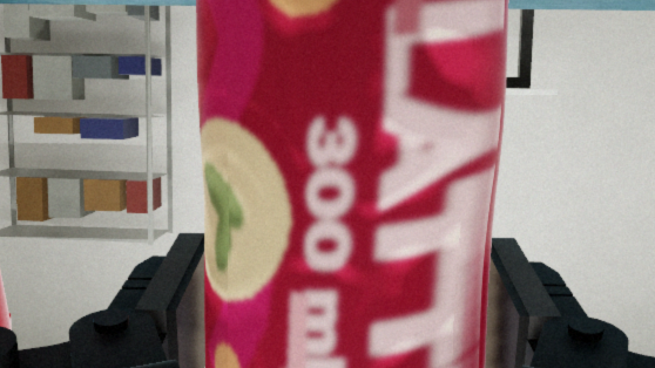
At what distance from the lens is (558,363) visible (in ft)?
0.335

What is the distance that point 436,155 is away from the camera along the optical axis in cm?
11.4

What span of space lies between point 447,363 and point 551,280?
3.0 centimetres

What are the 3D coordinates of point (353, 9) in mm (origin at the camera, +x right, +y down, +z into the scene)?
(4, -25, 108)

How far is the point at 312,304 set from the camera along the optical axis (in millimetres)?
115

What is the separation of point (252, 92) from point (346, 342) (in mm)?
41

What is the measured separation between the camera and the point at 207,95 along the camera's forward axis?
0.408ft

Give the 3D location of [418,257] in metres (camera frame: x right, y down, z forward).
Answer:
(0.014, 0.011, 0.116)

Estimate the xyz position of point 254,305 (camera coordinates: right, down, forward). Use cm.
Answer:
(-1.2, 1.9, 11.9)

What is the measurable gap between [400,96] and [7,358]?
2.60 inches

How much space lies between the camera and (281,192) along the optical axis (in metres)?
0.114

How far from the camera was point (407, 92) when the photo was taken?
0.363 ft

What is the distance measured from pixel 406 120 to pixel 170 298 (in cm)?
4.8

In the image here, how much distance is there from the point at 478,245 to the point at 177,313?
5.0 cm

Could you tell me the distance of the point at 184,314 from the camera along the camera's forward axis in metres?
0.125

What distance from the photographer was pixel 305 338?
0.116 metres

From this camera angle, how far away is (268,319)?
0.118 meters
